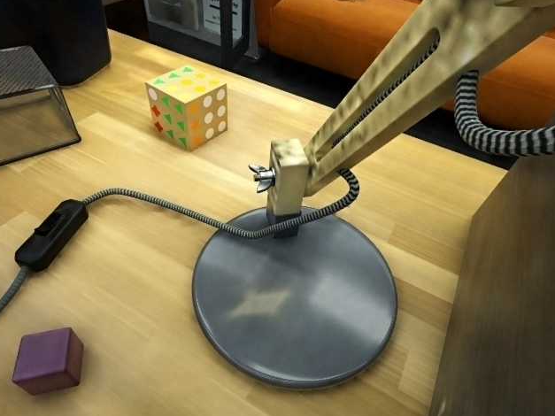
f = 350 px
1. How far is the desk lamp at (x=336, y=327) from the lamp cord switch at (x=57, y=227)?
212 mm
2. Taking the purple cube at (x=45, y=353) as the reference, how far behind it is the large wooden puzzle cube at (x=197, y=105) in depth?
144 mm
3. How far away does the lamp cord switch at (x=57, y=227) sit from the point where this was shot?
258 mm
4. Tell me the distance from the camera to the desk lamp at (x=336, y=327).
232 mm
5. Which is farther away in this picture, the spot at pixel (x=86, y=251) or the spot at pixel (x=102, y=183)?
the spot at pixel (x=102, y=183)
